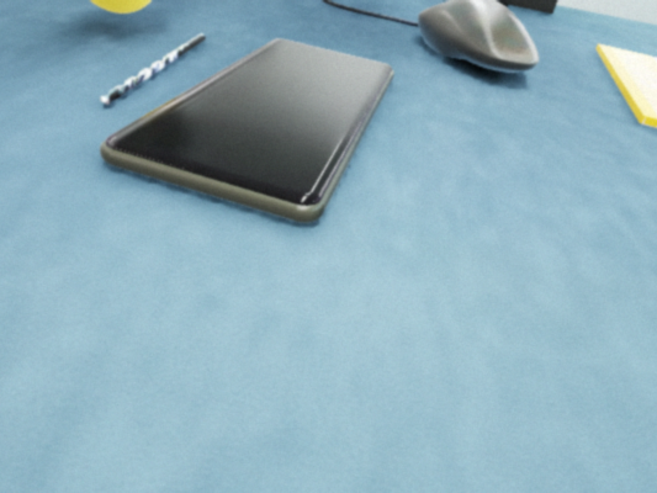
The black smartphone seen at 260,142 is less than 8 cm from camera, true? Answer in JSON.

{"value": false}

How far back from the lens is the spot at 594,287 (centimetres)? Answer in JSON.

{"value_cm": 15.2}

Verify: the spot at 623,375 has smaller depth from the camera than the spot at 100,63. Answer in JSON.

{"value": true}

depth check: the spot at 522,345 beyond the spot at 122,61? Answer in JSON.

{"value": false}

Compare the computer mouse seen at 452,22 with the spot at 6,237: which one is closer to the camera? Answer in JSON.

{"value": "spot at 6,237"}

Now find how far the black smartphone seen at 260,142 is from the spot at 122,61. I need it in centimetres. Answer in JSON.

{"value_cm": 11.6}

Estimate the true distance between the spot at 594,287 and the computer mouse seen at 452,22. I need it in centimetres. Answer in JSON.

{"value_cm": 23.7}

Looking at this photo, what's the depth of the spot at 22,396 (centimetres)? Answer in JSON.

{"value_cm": 9.5}

